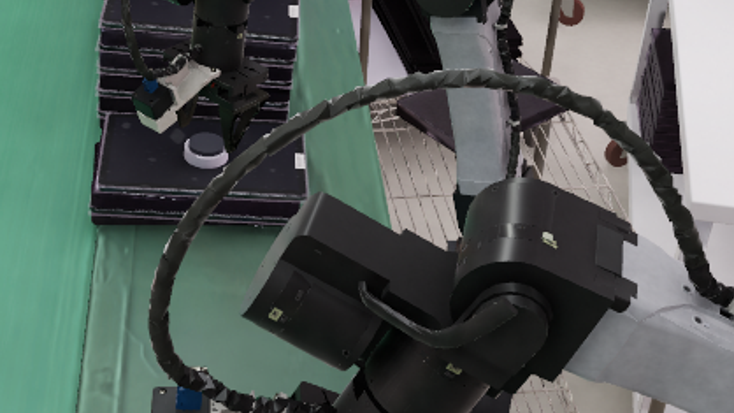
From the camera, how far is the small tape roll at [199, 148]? 1.47 m.
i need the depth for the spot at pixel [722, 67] 2.12 m.
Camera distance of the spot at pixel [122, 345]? 1.29 m.
